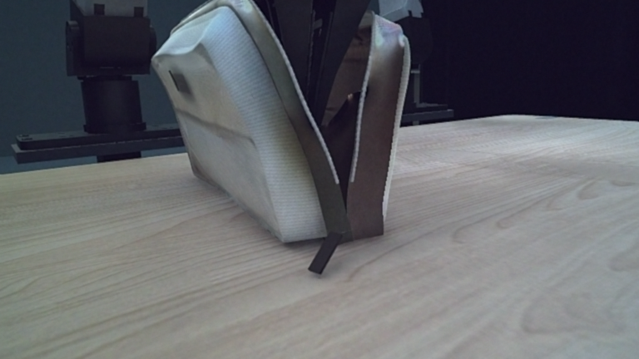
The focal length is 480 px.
the spot at x=631, y=74 depth from viewpoint = 1.525 m
the white pencil case near x=239, y=106 depth (from camera) = 0.189 m
the spot at x=22, y=160 depth value = 0.482 m
true distance the spot at x=185, y=282 to the white pencil case near x=239, y=106 = 0.072 m
foreground pick, the spot at x=526, y=145 vs the spot at x=185, y=282 = The spot at x=185, y=282
foreground pick, the spot at x=585, y=66 vs the spot at x=239, y=81 = The spot at x=239, y=81
the spot at x=596, y=213 camera range = 0.255 m
spatial distance the spot at x=585, y=66 to the spot at x=239, y=81 = 1.746 m
